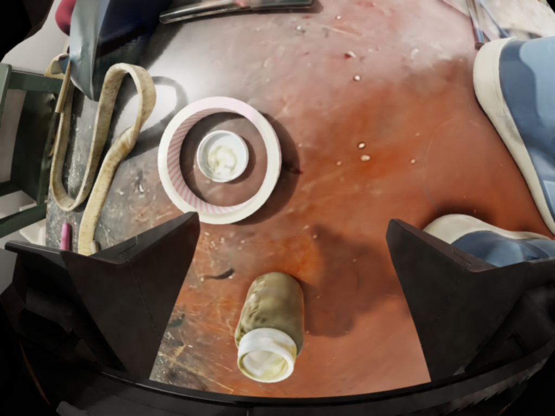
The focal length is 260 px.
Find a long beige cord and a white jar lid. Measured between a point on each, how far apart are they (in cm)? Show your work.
Long beige cord: pixel (92, 207), depth ≈ 21.1 cm
White jar lid: pixel (216, 151), depth ≈ 19.8 cm
Offset in the image plane ≈ 14.2 cm
Depth offset = 21.1 - 19.8 = 1.3 cm
Straight-line distance = √(offset in the image plane² + depth offset²) = √(14.2² + 1.3²) = 14.3 cm
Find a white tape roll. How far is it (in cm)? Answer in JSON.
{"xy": [167, 155], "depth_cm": 18.1}
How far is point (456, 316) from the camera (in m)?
0.062
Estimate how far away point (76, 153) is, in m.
0.208
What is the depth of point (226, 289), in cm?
22.7
